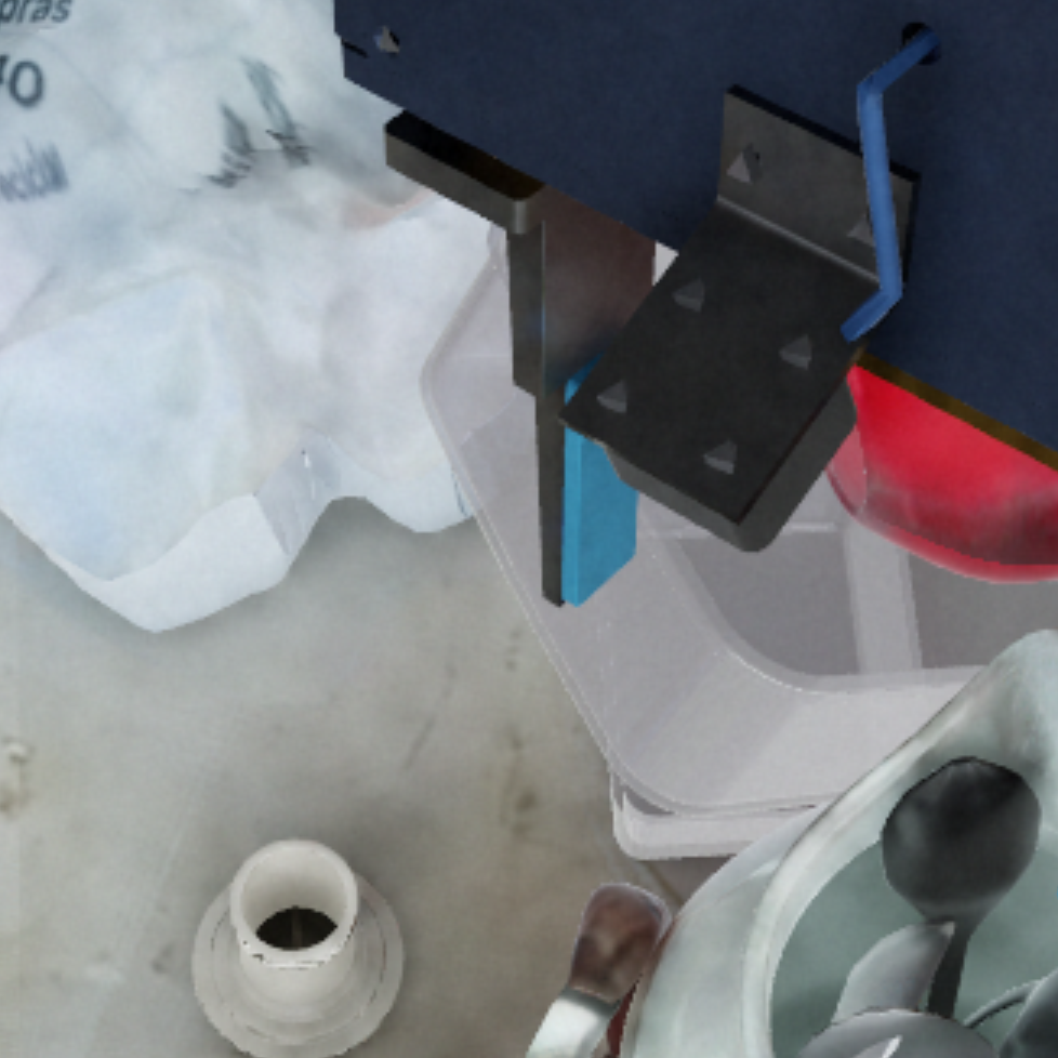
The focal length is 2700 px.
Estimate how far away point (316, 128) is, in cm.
67.9
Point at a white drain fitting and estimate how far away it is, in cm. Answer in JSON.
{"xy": [293, 1010], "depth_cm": 63.8}
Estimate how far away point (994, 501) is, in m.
0.593
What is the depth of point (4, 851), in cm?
65.9
